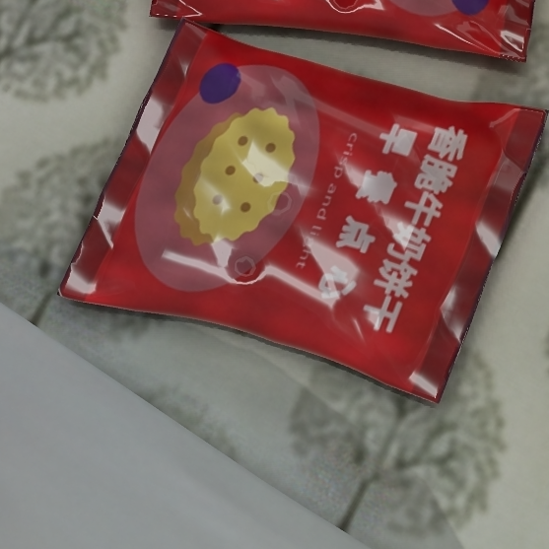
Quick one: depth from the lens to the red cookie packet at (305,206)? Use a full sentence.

The photo places the red cookie packet at (305,206) at a depth of 306mm.

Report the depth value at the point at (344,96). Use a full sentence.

The distance from the camera to the point at (344,96) is 313mm.

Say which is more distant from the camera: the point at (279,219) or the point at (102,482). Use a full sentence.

Between the point at (279,219) and the point at (102,482), the one lying at greater depth is the point at (279,219).

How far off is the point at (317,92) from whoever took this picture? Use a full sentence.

The point at (317,92) lies at roughly 313mm from the camera.

